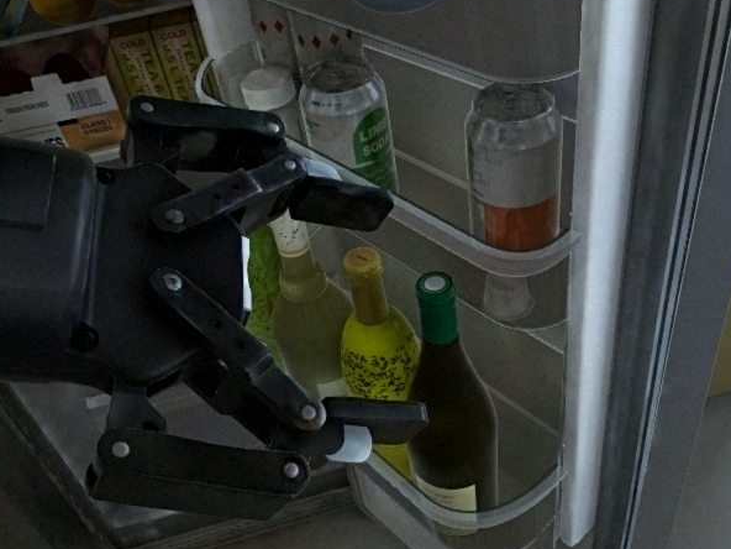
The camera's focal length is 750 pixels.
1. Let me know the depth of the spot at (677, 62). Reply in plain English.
Looks like 37.8 centimeters.
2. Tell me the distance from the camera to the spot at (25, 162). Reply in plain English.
20.8 centimeters from the camera.
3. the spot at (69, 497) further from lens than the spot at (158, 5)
yes
